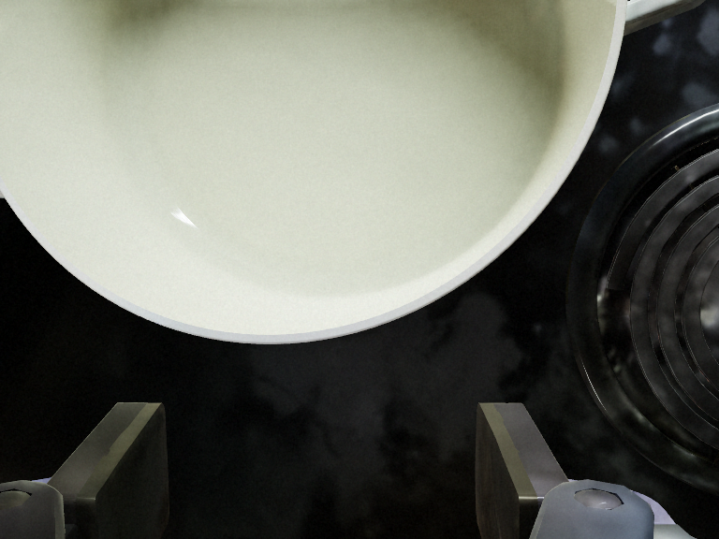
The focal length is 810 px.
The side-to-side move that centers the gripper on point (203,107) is three inches left.
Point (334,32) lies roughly eleven inches from the fingertips.
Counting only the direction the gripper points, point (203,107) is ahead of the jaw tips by eleven inches.
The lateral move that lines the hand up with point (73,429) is six inches left.
